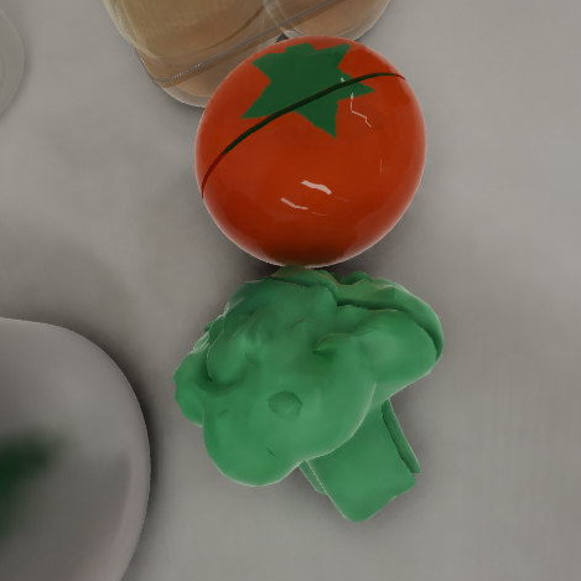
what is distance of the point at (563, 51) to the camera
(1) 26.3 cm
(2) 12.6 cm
(2) 12.6 cm
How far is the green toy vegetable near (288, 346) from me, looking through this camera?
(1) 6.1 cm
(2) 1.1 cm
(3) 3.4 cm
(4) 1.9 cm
(1) 6.1 cm
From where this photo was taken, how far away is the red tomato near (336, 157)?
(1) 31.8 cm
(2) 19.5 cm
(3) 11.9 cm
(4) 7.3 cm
(4) 7.3 cm
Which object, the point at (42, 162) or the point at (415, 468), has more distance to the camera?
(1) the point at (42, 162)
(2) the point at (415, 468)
(1) the point at (42, 162)
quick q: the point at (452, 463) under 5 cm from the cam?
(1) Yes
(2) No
(2) No
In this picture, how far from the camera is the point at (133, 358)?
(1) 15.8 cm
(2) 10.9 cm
(2) 10.9 cm
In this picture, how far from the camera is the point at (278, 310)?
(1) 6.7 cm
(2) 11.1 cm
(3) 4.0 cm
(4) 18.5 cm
(1) 6.7 cm
